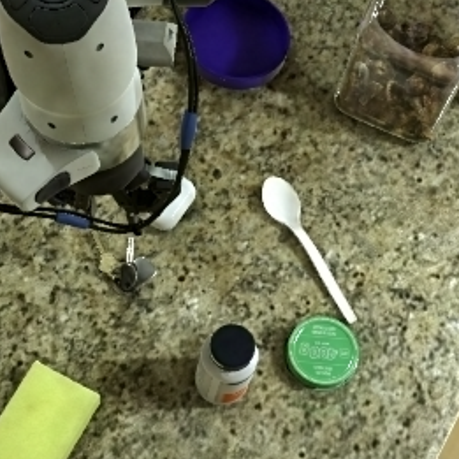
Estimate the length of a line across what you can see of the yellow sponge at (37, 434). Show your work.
Physical size ≈ 7.0 cm
Opposite edges: (1, 413), (68, 453)
Size in pixels = √((68 − 1)² + (453 − 413)²) = 78 px
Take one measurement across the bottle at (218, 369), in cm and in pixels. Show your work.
Physical size ≈ 4.8 cm
Opposite edges: (198, 364), (251, 379)
Size in pixels = √((251 − 198)² + (379 − 364)²) = 55 px
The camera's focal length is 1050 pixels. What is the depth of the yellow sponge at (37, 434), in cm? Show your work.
Distance = focal length × physical size / size in pixels = 1050 × 7.0 / 78 = 94.2 cm
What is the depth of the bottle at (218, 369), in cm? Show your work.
Distance = focal length × physical size / size in pixels = 1050 × 4.8 / 55 = 91.6 cm
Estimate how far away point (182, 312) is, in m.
1.020
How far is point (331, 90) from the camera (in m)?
1.135
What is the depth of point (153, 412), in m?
0.981
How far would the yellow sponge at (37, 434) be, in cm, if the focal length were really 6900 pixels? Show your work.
Distance = focal length × physical size / size in pixels = 6900 × 7.0 / 78 = 619.2 cm
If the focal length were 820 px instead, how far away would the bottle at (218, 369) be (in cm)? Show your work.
Distance = focal length × physical size / size in pixels = 820 × 4.8 / 55 = 71.6 cm
